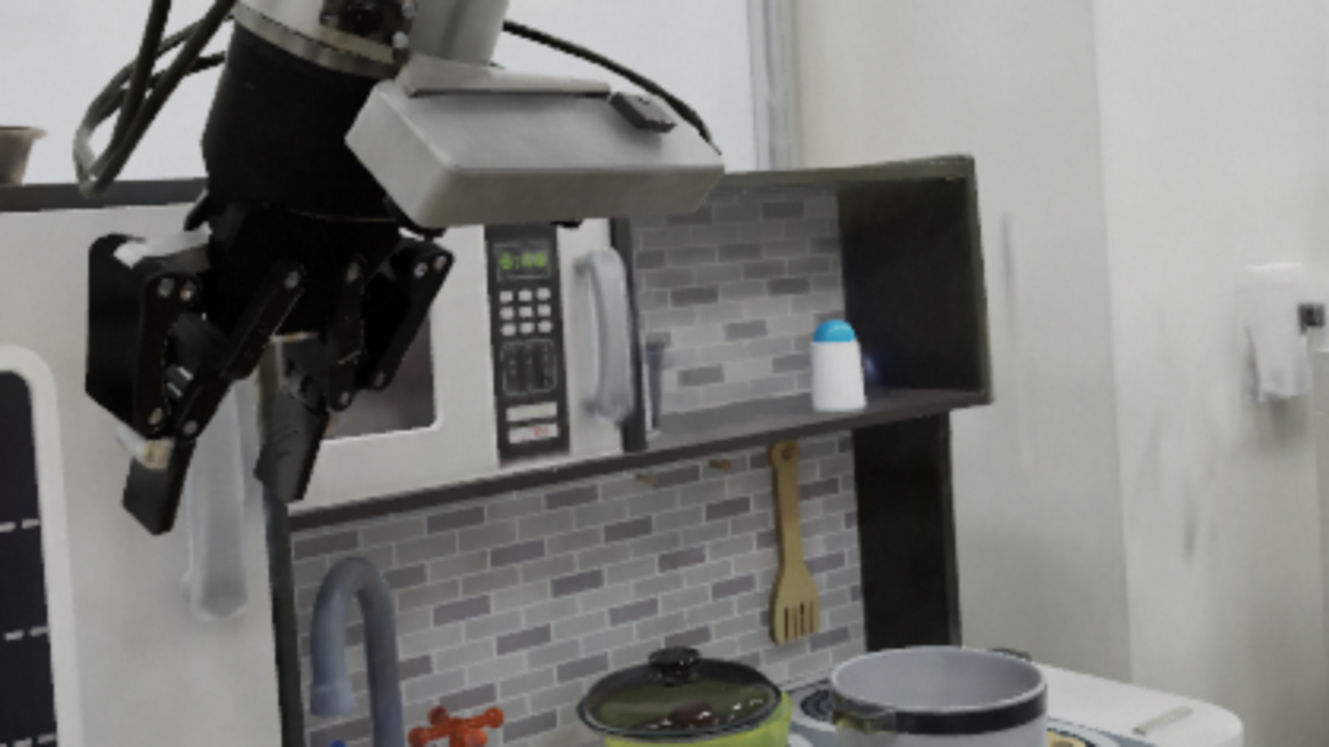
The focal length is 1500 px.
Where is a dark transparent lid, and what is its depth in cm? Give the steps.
Position in the image: (738, 697)
Edges: (585, 694), (780, 694)
Apparent size = 780 − 585 = 195 px
True size ≈ 11.6 cm
Depth = focal length × true size / apparent size = 1500 × 11.6 / 195 = 89.2 cm
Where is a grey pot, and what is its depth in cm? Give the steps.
Position in the image: (944, 713)
Edges: (836, 726), (1046, 726)
Apparent size = 1046 − 836 = 210 px
True size ≈ 12.1 cm
Depth = focal length × true size / apparent size = 1500 × 12.1 / 210 = 86.4 cm
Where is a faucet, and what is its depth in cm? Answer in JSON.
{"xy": [378, 644], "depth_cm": 83.5}
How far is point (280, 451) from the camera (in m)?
0.546
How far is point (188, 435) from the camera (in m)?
0.481
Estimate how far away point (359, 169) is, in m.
0.450
